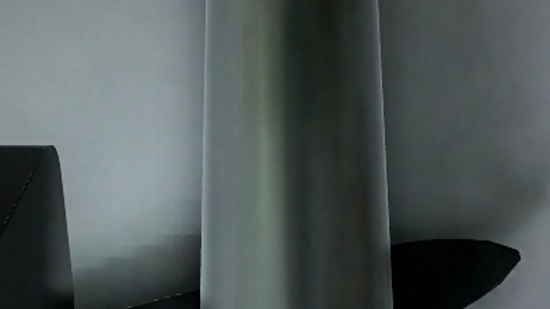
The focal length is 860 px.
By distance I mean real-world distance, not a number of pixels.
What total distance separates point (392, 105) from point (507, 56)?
0.025 meters

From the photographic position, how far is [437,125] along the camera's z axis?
0.156m

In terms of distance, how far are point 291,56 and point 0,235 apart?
6.4 centimetres

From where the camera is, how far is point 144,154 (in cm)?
14.5

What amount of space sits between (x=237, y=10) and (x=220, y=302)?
0.139 feet

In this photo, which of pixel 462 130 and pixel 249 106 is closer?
pixel 249 106

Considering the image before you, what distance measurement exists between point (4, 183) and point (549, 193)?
0.366ft

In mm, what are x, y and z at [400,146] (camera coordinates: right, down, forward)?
(22, -1, 154)

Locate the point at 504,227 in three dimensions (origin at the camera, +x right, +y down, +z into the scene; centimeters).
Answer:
(4.1, 1.3, 15.5)

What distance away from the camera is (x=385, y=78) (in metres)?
0.156

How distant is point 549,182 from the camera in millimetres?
158

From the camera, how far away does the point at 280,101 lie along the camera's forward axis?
4.77 inches

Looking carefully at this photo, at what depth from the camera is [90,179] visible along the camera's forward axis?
142 mm

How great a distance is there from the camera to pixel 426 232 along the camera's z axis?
15.2 cm

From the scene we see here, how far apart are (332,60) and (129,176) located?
42 millimetres

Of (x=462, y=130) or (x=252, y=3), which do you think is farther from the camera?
(x=462, y=130)

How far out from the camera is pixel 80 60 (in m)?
0.145

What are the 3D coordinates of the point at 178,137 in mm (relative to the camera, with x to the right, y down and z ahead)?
(-16, -3, 146)

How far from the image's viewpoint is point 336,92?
123mm

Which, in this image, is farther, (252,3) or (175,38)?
(175,38)

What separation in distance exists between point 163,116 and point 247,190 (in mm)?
33
